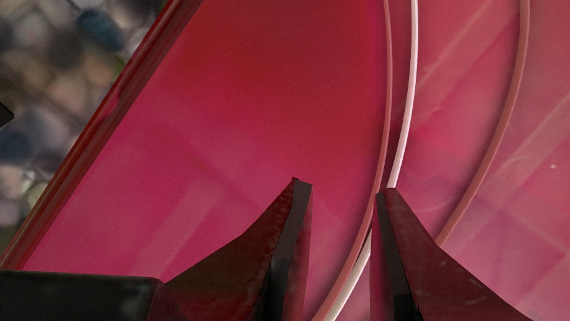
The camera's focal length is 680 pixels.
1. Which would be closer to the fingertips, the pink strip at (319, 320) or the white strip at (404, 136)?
the white strip
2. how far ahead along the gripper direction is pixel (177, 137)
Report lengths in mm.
49 millimeters
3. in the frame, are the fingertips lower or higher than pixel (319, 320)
higher
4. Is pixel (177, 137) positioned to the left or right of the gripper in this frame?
left
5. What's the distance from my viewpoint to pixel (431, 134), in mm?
219 millimeters
